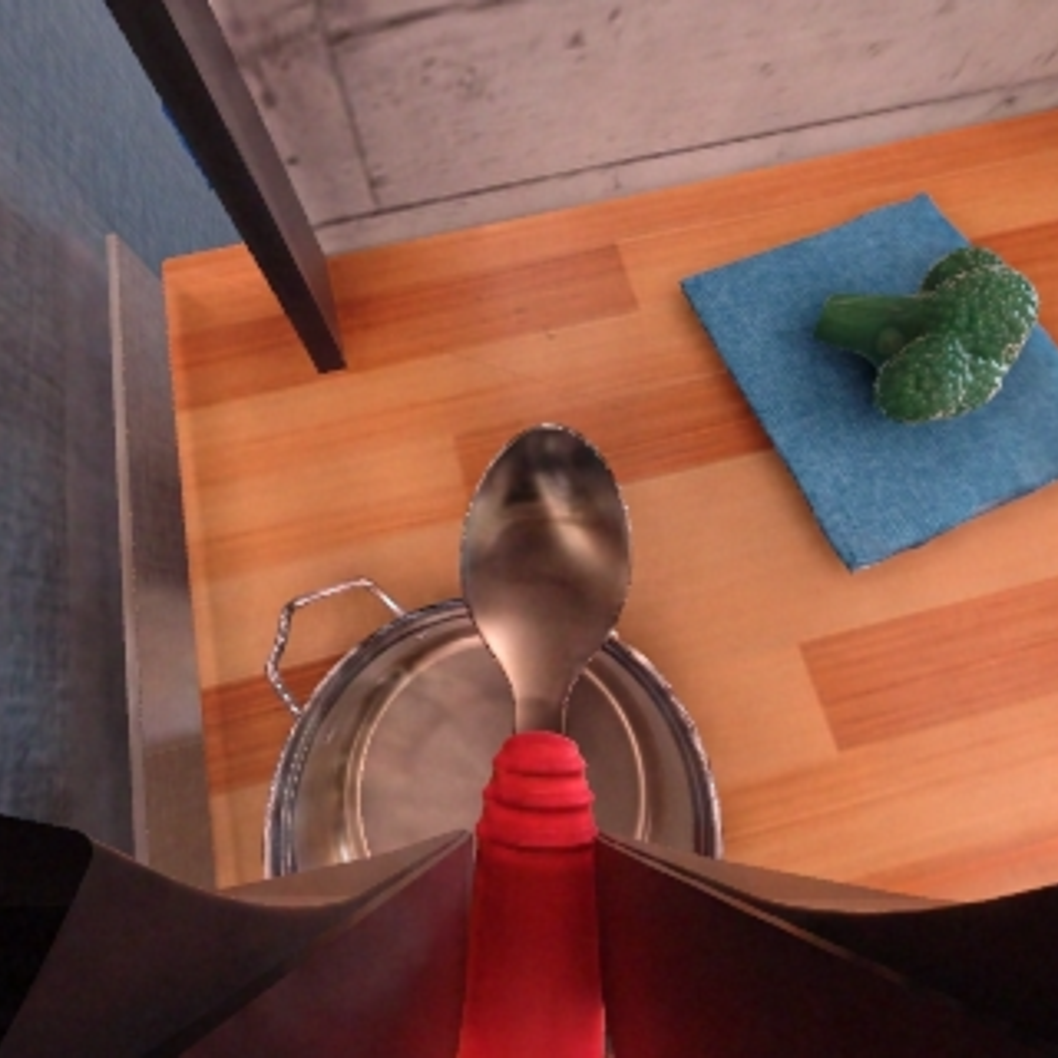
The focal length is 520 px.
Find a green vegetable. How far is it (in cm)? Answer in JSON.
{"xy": [970, 328], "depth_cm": 13.6}
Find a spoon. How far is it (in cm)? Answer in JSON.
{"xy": [537, 517], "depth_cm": 10.1}
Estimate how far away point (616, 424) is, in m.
0.169
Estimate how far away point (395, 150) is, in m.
0.156
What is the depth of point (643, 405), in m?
0.171
